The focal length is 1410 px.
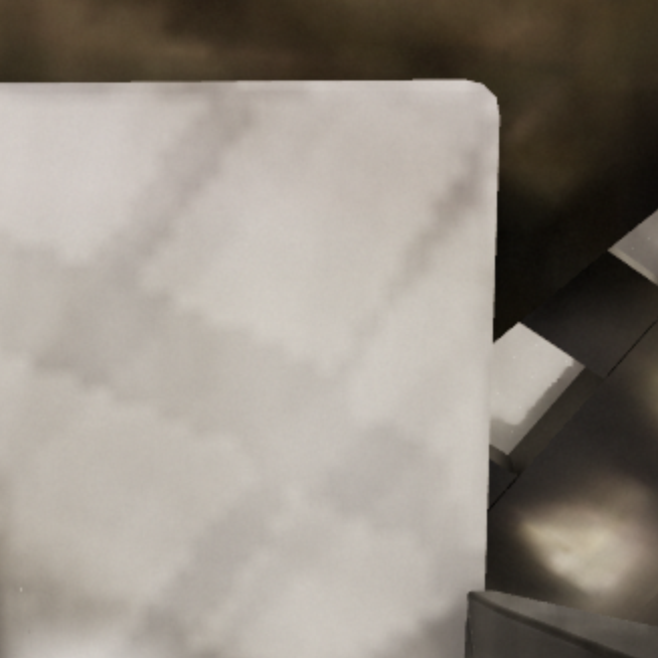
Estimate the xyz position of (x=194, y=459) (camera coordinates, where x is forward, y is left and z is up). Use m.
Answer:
(0.115, 0.011, -0.011)

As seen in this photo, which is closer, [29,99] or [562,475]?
[29,99]

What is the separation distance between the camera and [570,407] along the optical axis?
0.170 metres

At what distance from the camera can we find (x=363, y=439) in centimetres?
11.5

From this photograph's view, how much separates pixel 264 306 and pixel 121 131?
18 millimetres

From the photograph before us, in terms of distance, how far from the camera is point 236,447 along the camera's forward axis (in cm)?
11.5

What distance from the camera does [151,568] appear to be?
0.118 m

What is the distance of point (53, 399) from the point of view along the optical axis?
0.372 feet

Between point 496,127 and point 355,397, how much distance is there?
24 mm

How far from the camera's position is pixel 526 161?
0.154m

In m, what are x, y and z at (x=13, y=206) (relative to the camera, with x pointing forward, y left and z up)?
(0.109, 0.025, 0.010)

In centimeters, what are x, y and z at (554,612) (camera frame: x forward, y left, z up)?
(9.8, -1.5, -1.9)

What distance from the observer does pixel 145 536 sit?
11.7cm

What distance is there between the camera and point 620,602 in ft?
0.592

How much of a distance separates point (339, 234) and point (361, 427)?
1.6cm

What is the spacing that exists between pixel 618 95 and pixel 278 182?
0.185 feet

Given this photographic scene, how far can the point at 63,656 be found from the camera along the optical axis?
0.120 meters

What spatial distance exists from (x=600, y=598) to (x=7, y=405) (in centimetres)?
9.4
